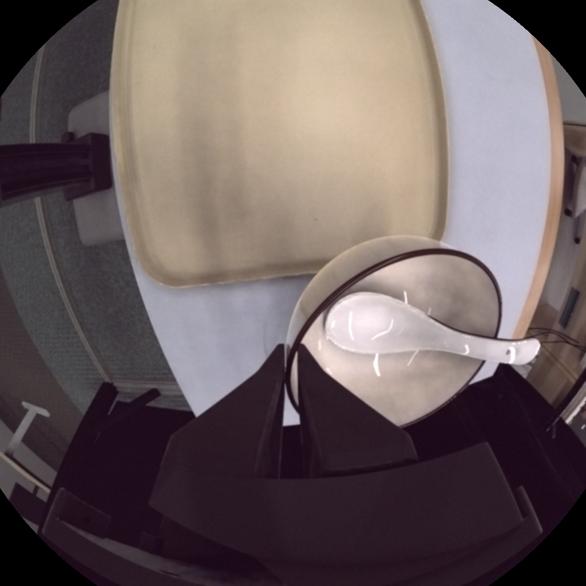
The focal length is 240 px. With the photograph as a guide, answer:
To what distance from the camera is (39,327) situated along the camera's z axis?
0.869m

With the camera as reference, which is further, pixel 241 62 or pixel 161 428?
pixel 161 428

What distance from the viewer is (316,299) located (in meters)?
0.087

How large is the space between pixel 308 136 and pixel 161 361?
116.3 cm

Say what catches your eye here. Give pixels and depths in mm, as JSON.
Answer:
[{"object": "white ceramic spoon", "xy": [373, 331], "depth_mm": 146}]

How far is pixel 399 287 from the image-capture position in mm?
144

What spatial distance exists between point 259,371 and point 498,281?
312 mm

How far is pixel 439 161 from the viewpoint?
160 millimetres

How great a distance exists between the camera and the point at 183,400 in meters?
1.152

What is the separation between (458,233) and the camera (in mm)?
197

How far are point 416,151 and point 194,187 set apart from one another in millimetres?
182

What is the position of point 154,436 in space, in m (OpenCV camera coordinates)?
(-0.714, 0.740, 0.959)

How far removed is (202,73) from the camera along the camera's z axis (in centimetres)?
12.1

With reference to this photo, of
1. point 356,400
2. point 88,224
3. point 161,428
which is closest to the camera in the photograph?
point 356,400

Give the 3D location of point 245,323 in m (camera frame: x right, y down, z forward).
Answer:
(-0.045, 0.029, 0.224)

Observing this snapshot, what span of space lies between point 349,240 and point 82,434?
1.351 meters

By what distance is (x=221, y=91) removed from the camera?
5.12 inches

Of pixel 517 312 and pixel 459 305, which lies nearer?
pixel 459 305
